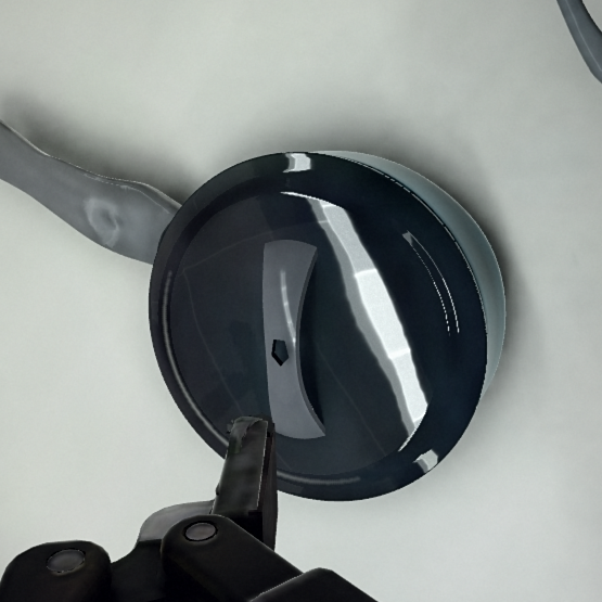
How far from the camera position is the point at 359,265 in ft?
0.73

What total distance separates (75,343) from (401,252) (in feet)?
0.52

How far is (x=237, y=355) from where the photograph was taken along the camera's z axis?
247mm

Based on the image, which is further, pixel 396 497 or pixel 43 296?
pixel 43 296

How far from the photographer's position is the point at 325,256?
0.23 meters

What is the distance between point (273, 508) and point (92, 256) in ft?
0.59

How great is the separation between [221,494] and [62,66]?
212 mm

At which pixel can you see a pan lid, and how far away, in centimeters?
(258, 311), 24.0 centimeters

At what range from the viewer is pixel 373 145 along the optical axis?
0.820ft

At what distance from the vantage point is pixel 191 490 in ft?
1.03

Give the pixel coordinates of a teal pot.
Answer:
[598,53]

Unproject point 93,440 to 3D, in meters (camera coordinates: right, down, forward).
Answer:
(-0.087, 0.059, 0.328)

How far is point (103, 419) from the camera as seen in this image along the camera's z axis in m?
0.32

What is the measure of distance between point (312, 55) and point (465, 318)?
99mm

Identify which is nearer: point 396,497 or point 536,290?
point 536,290

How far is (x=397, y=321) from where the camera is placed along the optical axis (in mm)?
224

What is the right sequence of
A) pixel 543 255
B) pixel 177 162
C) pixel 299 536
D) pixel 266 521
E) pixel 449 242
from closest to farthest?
pixel 266 521
pixel 449 242
pixel 543 255
pixel 177 162
pixel 299 536

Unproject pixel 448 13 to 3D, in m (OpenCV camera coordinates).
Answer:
(0.044, -0.086, 0.231)

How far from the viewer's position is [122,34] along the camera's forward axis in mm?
275
